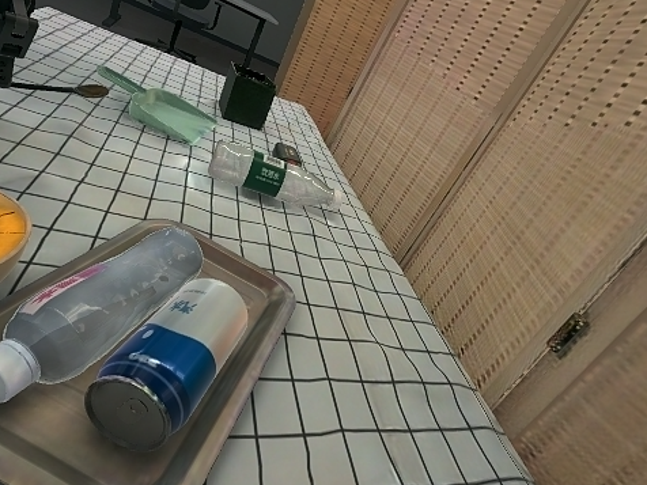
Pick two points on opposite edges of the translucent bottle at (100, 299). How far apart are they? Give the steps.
True size ≈ 13.8 cm
Opposite edges: (31, 353), (188, 233)
Size in pixels = √((188 − 31)² + (353 − 233)²) = 198 px
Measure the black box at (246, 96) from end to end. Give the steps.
True size ≈ 11.3 cm
Opposite edges: (223, 88), (271, 105)
Size in pixels = √((271 − 223)² + (105 − 88)²) = 51 px
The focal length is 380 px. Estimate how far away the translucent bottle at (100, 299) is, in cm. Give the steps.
Depth = focal length × true size / size in pixels = 380 × 13.8 / 198 = 26.5 cm
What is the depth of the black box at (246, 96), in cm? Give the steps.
Depth = focal length × true size / size in pixels = 380 × 11.3 / 51 = 84.2 cm
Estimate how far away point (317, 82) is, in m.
1.530
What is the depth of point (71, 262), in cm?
32.0
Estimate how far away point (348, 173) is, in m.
1.139
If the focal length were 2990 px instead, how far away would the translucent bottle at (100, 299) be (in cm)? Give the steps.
Depth = focal length × true size / size in pixels = 2990 × 13.8 / 198 = 208.4 cm
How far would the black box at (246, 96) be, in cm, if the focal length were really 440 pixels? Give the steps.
Depth = focal length × true size / size in pixels = 440 × 11.3 / 51 = 97.5 cm
